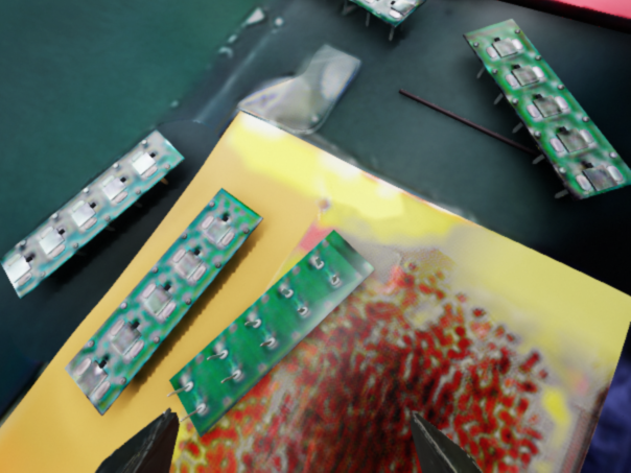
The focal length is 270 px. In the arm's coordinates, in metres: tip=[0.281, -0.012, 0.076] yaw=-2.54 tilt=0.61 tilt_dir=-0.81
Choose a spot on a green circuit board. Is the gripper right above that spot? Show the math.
Green circuit board: pixel (199, 382)
Going straight down, the gripper lands at: (308, 365)
Error right in the image ≈ -0.073 m
Error up in the image ≈ -0.012 m
Image right, in the arm's axes = (cos(yaw), sin(yaw)) = (cos(-2.54), sin(-2.54)) = (-0.824, -0.566)
Image up, in the arm's axes = (-sin(yaw), cos(yaw)) = (0.566, -0.824)
Move = error right × image right + error up × image up = -0.073 × (-0.824, -0.566) + (-0.012) × (0.566, -0.824) = (0.053, 0.051) m
Goal = tip + move = (0.281, -0.012) + (0.053, 0.051) = (0.334, 0.039) m
Length of the move = √(0.053² + 0.051²) = 0.074 m
Lined up (within 0.02 m)? 0.074 ≥ 0.02, so no
